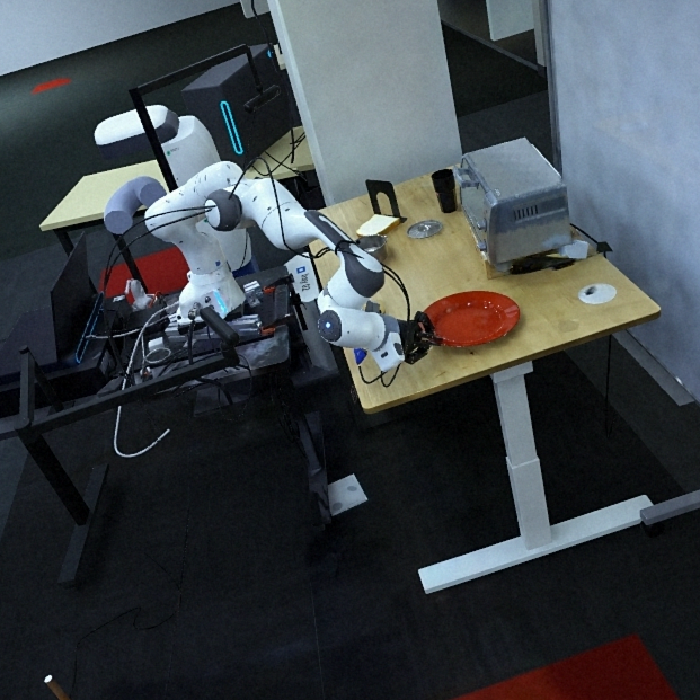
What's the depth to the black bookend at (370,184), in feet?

8.0 ft

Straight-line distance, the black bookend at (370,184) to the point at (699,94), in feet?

3.5 ft

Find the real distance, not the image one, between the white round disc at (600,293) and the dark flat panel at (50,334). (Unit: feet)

5.4 ft

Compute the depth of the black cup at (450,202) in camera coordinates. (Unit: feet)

7.8 ft

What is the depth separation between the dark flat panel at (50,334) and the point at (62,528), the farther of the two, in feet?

1.9 ft

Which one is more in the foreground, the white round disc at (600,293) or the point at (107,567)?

the white round disc at (600,293)

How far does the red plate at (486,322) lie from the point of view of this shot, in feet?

6.1 ft

